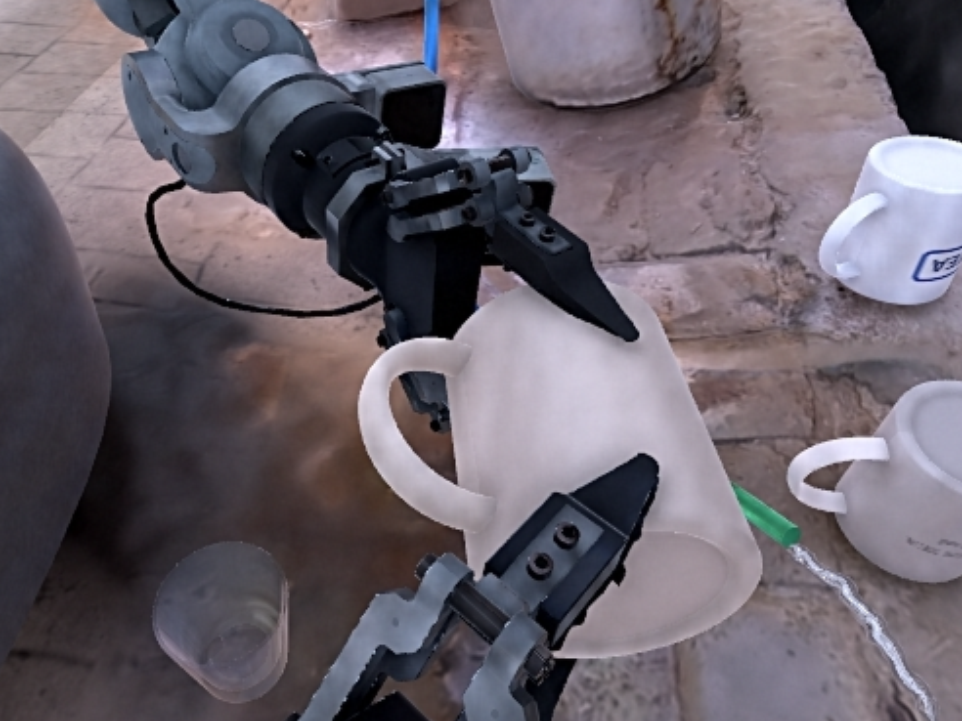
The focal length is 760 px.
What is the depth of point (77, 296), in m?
0.484
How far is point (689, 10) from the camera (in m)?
0.852
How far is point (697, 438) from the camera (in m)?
0.217
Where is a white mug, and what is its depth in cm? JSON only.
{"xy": [892, 503], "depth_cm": 43.1}
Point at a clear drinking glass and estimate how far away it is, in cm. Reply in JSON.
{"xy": [245, 587], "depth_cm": 47.8}
